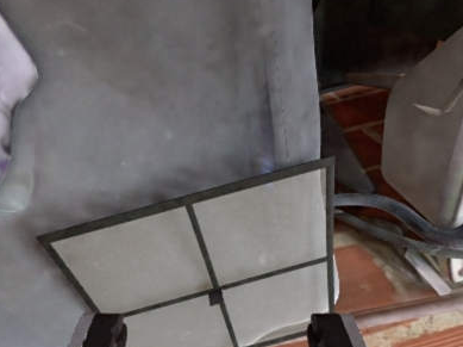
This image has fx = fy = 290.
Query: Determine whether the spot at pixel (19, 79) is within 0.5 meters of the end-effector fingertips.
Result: yes
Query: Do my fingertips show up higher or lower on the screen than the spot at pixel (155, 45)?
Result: lower
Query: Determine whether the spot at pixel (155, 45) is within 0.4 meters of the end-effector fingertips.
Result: yes
